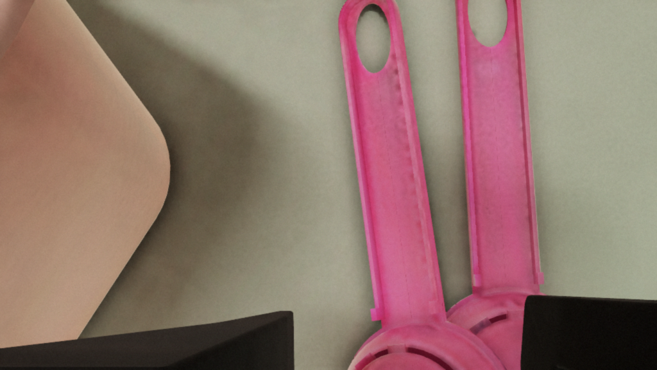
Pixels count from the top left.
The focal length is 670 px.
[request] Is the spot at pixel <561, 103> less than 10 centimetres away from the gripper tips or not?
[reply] no
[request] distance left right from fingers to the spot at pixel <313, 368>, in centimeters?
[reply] left: 1.9
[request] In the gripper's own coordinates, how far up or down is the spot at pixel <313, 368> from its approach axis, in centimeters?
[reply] down: 6.6
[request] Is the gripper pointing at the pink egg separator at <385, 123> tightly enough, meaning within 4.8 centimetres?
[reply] yes
